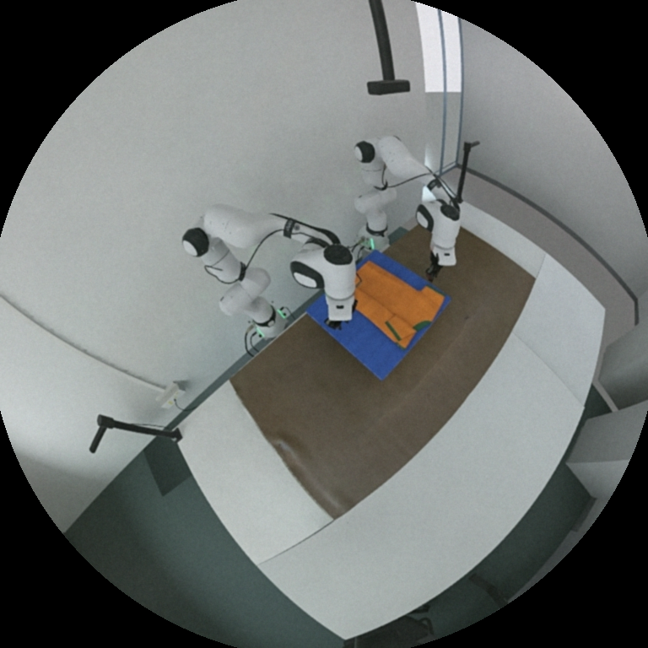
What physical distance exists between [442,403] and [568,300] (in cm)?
108.0

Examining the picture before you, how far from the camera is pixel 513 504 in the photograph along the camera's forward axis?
1.651 feet

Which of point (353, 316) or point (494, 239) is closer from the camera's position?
point (353, 316)

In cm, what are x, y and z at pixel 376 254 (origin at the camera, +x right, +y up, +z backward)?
(26.1, 34.5, -109.1)

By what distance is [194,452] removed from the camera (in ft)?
2.913

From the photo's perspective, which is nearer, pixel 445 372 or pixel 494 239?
pixel 445 372

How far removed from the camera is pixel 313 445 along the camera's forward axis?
82.7 cm

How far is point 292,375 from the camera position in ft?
3.227

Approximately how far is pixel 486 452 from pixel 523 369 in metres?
0.405

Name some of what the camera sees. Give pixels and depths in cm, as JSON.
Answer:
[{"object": "board", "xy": [362, 328], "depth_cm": 92.5}, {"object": "shirt", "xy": [399, 315], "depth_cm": 91.3}]

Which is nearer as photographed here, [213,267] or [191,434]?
[213,267]

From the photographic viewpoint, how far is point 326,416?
875mm

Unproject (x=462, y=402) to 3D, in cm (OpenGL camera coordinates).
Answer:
(55.4, -31.5, -77.1)

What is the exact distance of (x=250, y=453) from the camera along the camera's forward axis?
854mm

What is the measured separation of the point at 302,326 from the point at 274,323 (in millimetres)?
157

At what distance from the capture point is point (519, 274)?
3.158ft

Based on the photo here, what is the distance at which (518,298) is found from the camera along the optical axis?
0.907 metres

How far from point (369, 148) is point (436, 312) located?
0.731m
